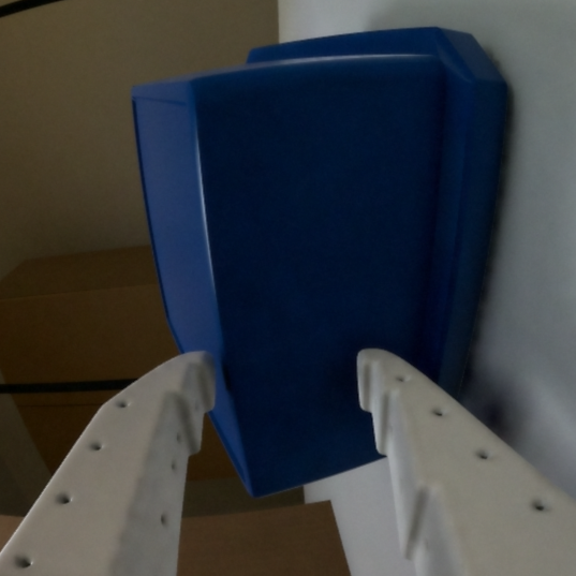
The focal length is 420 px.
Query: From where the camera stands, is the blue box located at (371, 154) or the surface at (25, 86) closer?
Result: The blue box located at (371, 154).
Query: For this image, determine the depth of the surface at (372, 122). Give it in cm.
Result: 6.3 centimetres.
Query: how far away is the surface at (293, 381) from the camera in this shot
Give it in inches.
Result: 3.2 inches.
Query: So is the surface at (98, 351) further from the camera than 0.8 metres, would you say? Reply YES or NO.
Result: YES.
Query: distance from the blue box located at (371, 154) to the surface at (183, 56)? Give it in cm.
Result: 166.7 centimetres.
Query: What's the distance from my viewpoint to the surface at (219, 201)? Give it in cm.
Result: 6.0 centimetres.
